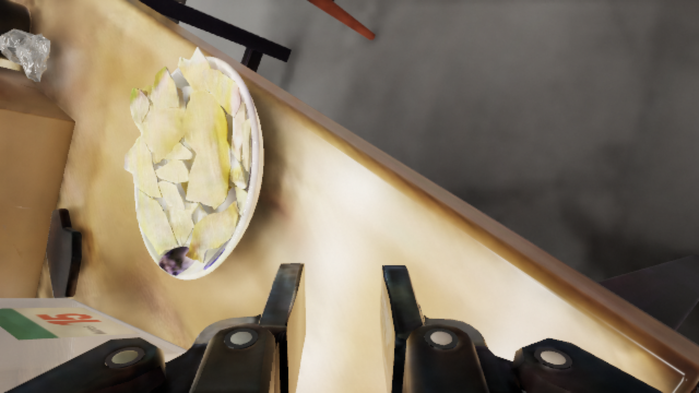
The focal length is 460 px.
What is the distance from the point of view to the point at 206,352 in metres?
0.08

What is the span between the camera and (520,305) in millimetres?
175

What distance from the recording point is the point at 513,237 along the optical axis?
202 millimetres

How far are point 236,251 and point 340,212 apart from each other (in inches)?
3.54

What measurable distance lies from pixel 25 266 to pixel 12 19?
331 mm

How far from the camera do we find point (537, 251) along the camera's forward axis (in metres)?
0.20

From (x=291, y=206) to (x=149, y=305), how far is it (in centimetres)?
17.5

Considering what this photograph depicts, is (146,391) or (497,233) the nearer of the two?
(146,391)

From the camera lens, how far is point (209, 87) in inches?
10.79

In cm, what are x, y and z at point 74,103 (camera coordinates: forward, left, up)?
(49.5, 29.4, 10.0)

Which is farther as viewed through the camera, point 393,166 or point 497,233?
point 393,166

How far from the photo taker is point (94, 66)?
1.532 ft

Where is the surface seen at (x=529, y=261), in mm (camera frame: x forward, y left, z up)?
(177, -69, -25)

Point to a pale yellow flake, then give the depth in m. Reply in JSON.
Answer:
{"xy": [145, 215], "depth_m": 0.310}

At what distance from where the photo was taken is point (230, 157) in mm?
267

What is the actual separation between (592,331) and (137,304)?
0.33 meters

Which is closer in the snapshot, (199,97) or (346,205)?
(346,205)

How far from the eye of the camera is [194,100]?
28.2 centimetres
